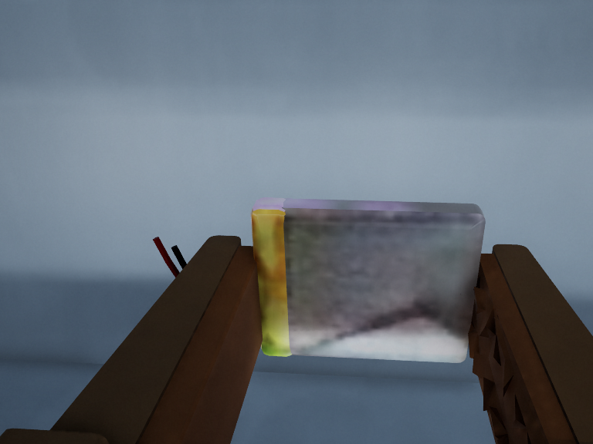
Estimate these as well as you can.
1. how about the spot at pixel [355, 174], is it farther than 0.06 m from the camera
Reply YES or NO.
YES
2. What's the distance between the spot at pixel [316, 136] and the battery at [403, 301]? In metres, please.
0.067
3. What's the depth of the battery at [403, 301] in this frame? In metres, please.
0.061
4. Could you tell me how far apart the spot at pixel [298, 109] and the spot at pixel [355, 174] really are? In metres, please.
0.021
